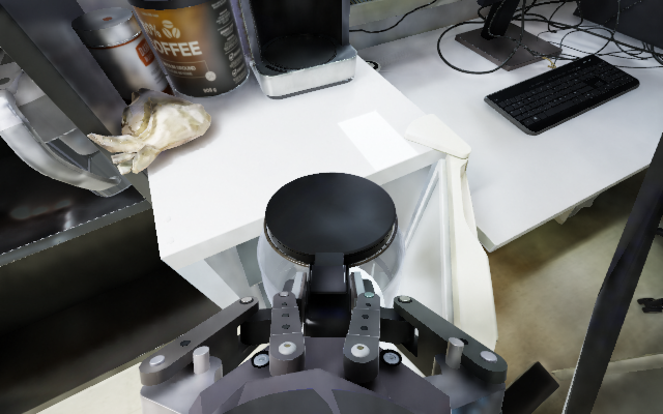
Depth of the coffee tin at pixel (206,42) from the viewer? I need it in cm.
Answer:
Roughly 48cm from the viewpoint.
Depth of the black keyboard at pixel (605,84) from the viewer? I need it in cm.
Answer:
Roughly 76cm from the viewpoint.
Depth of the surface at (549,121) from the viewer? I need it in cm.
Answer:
Roughly 68cm from the viewpoint.
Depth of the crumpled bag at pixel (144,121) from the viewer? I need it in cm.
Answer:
Roughly 42cm from the viewpoint.
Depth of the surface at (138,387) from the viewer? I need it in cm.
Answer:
Roughly 98cm from the viewpoint.
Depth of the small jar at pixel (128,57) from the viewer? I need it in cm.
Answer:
Roughly 45cm from the viewpoint.
